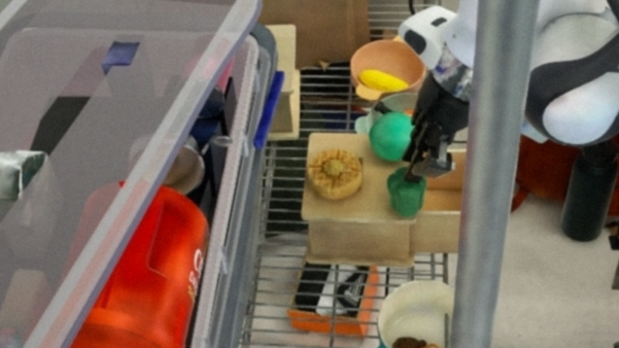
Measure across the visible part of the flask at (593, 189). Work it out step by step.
Actual size ≈ 9.0 cm
Edge pixels: (569, 183), (612, 194)
Size in pixels = sqrt((612 - 569)^2 + (194 - 183)^2) = 44 px
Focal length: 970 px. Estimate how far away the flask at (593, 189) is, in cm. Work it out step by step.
Distance = focal length * actual size / size in pixels = 970 * 9.0 / 44 = 198.4 cm
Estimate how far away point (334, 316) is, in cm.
129.8
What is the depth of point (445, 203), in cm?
139.0
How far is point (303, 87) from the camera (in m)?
2.079
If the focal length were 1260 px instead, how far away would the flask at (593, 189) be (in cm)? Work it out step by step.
Distance = focal length * actual size / size in pixels = 1260 * 9.0 / 44 = 257.7 cm
